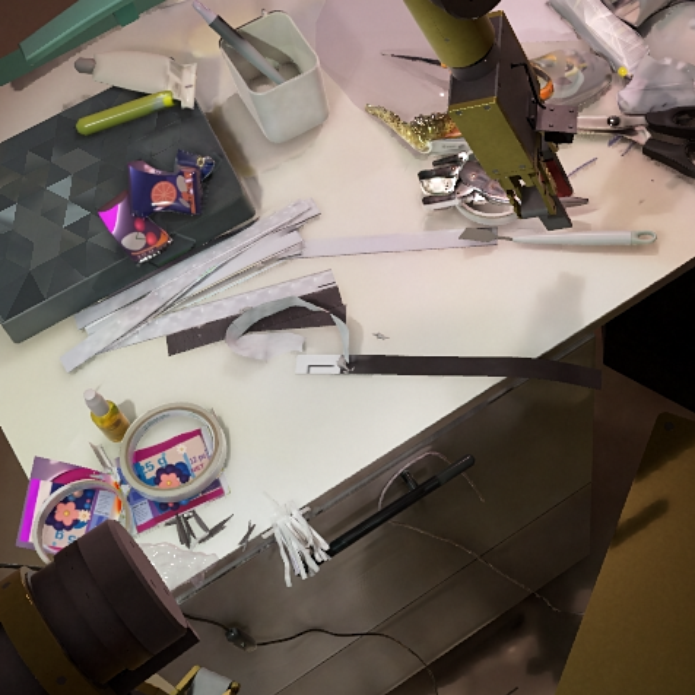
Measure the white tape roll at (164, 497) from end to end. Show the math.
Real size ≈ 9.6 cm
Endpoints: (119, 451), (226, 451)
Apparent size = 226 - 119 = 107 px
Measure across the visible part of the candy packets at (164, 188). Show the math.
Real size ≈ 6.9 cm
Endpoints: (128, 190), (201, 186)
Apparent size = √((201 - 128)² + (190 - 186)²) = 73 px
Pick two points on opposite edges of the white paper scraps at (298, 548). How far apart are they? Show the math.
Real size ≈ 5.9 cm
Endpoints: (283, 517), (312, 575)
Apparent size = √((312 - 283)² + (575 - 517)²) = 65 px
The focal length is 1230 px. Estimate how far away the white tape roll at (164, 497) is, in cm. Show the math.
Depth = focal length × real size / apparent size = 1230 × 9.6 / 107 = 110.4 cm
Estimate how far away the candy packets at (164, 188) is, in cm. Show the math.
Depth = focal length × real size / apparent size = 1230 × 6.9 / 73 = 116.3 cm
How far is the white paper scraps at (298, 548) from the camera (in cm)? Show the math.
Depth = focal length × real size / apparent size = 1230 × 5.9 / 65 = 111.6 cm
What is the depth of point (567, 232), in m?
1.176
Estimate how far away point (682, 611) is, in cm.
149.6
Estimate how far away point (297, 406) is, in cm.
112.3
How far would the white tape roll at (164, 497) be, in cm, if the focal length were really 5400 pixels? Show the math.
Depth = focal length × real size / apparent size = 5400 × 9.6 / 107 = 484.5 cm
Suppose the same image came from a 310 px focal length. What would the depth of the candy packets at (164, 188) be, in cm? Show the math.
Depth = focal length × real size / apparent size = 310 × 6.9 / 73 = 29.3 cm
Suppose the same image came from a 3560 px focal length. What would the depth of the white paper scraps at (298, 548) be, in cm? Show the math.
Depth = focal length × real size / apparent size = 3560 × 5.9 / 65 = 323.1 cm
